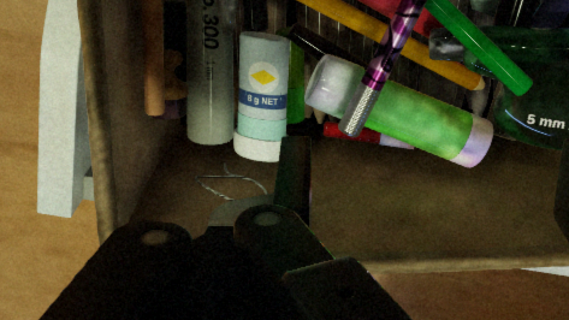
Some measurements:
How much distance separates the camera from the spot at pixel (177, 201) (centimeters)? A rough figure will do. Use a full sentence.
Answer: From the viewpoint of this photo, the spot at pixel (177, 201) is 27 cm away.
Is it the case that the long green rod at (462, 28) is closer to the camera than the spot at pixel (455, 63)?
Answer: yep
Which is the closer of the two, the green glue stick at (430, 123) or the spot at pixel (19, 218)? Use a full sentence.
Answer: Of the green glue stick at (430, 123) and the spot at pixel (19, 218), the one in front from the camera's view is the green glue stick at (430, 123).
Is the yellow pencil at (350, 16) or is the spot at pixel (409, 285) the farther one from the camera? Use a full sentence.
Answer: Of the pair the yellow pencil at (350, 16) and the spot at pixel (409, 285), the one farther out is the spot at pixel (409, 285).
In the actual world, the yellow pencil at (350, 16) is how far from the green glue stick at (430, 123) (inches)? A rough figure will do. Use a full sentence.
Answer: The distance of the yellow pencil at (350, 16) from the green glue stick at (430, 123) is about 2 in.
